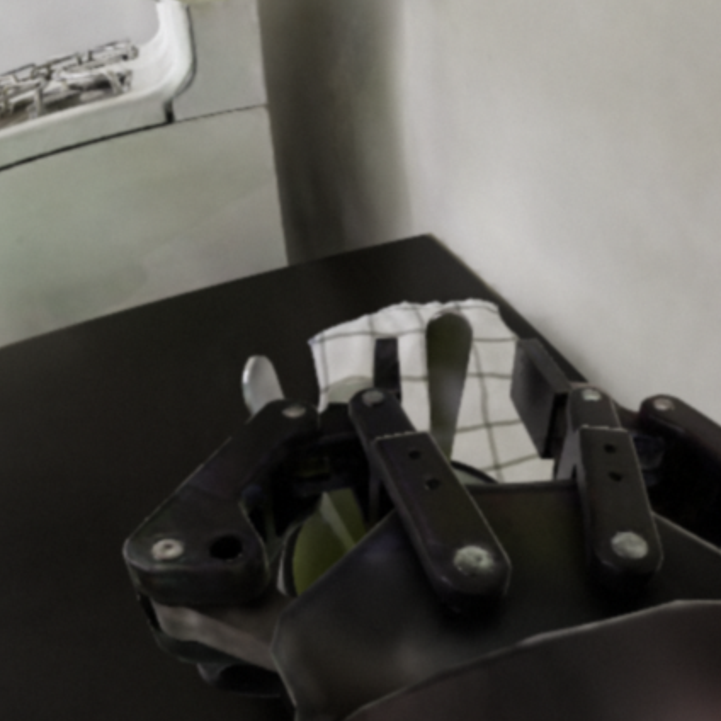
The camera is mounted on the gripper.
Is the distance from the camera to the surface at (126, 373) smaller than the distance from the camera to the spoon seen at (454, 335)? No.
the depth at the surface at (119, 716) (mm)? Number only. 213
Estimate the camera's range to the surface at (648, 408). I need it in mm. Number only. 119
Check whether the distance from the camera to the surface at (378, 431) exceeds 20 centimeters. No.
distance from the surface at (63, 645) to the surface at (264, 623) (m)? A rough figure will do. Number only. 0.25
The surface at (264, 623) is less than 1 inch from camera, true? No.
